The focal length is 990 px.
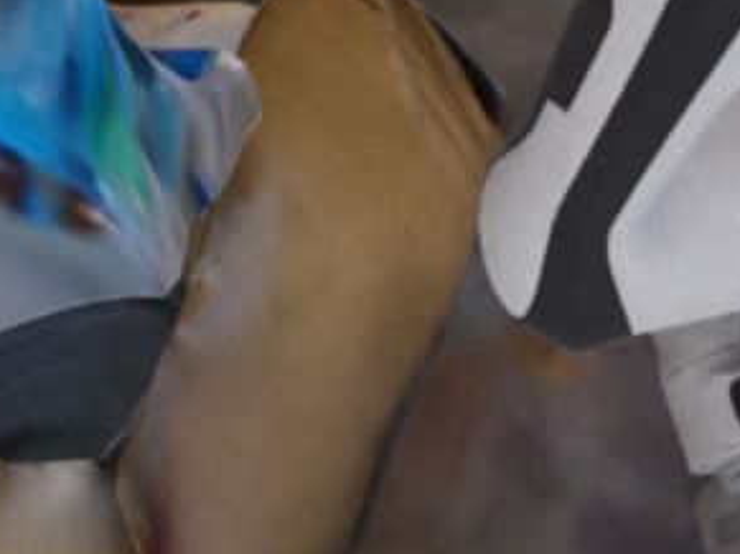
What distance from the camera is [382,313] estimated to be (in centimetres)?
49.5

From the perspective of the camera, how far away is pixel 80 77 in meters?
0.338

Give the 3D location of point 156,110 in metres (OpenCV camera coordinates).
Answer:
(-0.078, -0.062, 0.391)

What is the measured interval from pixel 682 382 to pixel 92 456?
269 millimetres

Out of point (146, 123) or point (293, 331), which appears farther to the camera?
point (293, 331)

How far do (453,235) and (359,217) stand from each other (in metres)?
0.072

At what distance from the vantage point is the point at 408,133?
56.2 cm

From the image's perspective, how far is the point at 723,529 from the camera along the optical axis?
50.4 centimetres

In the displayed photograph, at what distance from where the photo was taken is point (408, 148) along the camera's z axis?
1.831ft

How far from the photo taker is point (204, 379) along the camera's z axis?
40.5 cm

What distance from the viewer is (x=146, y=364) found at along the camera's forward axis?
49.8 cm

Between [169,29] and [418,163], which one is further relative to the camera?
[169,29]

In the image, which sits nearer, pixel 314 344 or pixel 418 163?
pixel 314 344

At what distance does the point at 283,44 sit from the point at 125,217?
0.231 m

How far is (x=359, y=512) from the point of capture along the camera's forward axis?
47.6 cm

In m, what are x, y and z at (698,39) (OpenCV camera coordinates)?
(0.086, -0.063, 0.253)

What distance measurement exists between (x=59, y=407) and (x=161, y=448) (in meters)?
0.091
